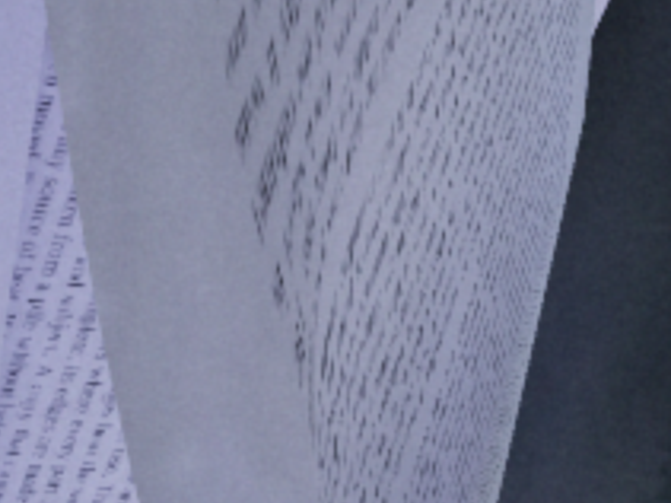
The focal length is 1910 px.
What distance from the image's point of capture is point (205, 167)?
4.00 inches

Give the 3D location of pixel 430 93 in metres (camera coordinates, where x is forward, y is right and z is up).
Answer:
(0.173, 0.009, 0.014)

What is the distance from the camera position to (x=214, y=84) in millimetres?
102

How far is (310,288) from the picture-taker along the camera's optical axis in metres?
0.12

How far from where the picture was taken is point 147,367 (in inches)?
3.83

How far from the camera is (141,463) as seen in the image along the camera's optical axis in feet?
0.32

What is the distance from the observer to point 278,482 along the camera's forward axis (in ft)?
0.35

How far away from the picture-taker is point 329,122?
13.1 cm

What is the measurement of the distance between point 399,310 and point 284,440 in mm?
68

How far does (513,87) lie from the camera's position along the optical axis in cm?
23.0

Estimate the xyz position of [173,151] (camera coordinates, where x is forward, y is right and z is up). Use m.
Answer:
(0.097, -0.008, 0.005)

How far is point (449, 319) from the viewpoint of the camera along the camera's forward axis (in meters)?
0.21

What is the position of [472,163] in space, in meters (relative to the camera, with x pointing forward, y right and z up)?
(0.206, 0.015, 0.009)
